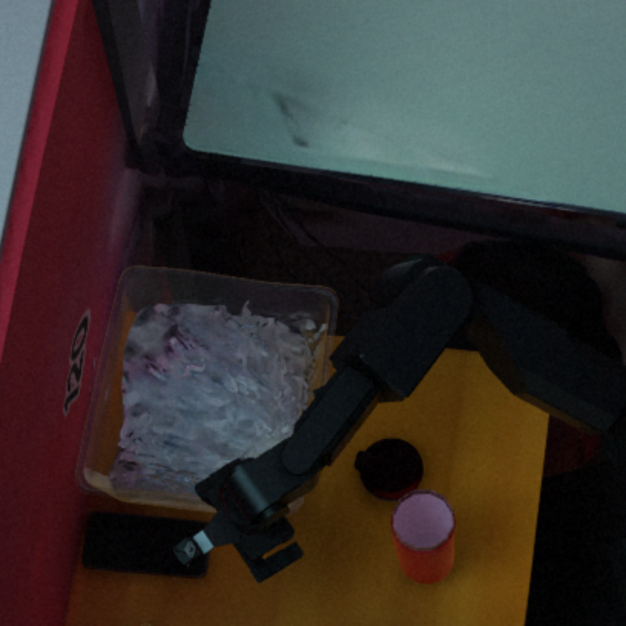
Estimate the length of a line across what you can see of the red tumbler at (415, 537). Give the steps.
Physical size ~ 7.6 cm
Opposite edges: (392, 537), (453, 537)
Apparent size = 453 - 392 = 61 px
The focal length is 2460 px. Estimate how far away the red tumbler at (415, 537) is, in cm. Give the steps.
Distance = focal length * physical size / apparent size = 2460 * 7.6 / 61 = 306.5 cm
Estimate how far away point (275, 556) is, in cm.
299.9
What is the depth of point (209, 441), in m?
3.182
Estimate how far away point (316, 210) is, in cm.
385.7
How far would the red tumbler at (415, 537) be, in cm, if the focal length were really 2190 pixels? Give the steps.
Distance = focal length * physical size / apparent size = 2190 * 7.6 / 61 = 272.9 cm
